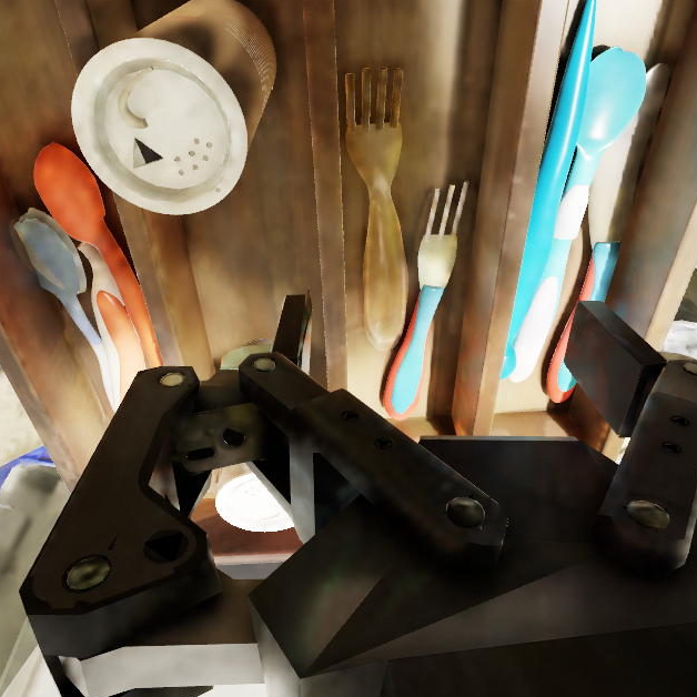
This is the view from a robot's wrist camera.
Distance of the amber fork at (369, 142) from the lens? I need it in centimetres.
Depth: 22.4 cm.
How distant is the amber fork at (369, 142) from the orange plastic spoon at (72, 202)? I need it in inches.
Straight line: 4.8 in.
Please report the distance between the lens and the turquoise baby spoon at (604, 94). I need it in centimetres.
21.5 cm from the camera.
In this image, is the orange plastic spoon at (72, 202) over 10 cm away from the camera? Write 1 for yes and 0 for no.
1
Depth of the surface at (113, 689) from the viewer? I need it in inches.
About 2.9 in.
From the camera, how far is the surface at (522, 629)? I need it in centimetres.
About 6.9 cm.
